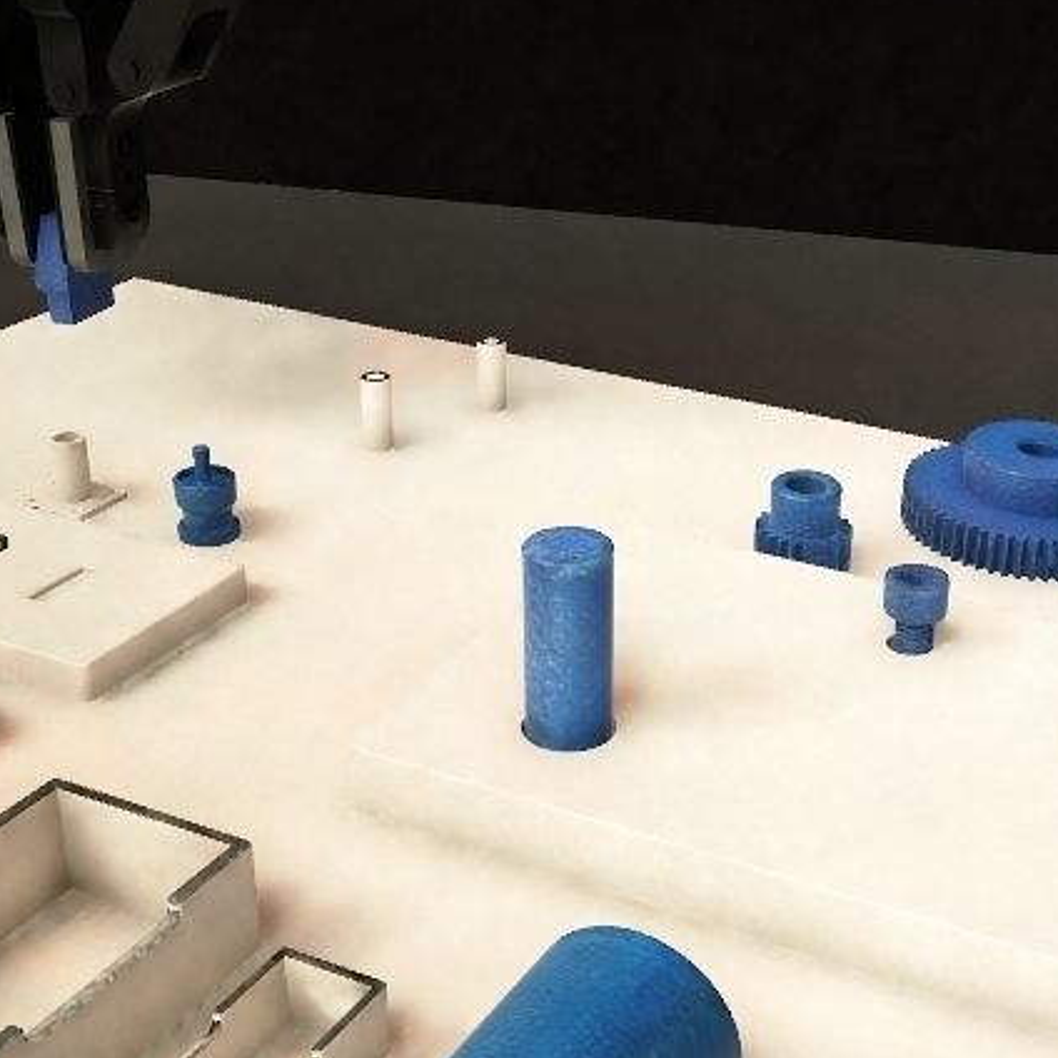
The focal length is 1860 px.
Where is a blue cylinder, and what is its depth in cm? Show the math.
Pixel: (580, 557)
Endpoints: (567, 527), (567, 751)
Size in the image = 751 - 527 = 224 px
Real size ≈ 3.9 cm
Depth = focal length × real size / size in the image = 1860 × 3.9 / 224 = 32.4 cm
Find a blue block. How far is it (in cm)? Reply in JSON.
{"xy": [68, 308], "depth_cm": 45.6}
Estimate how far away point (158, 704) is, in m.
0.36
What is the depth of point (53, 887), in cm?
30.2
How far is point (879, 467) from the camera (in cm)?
47.8
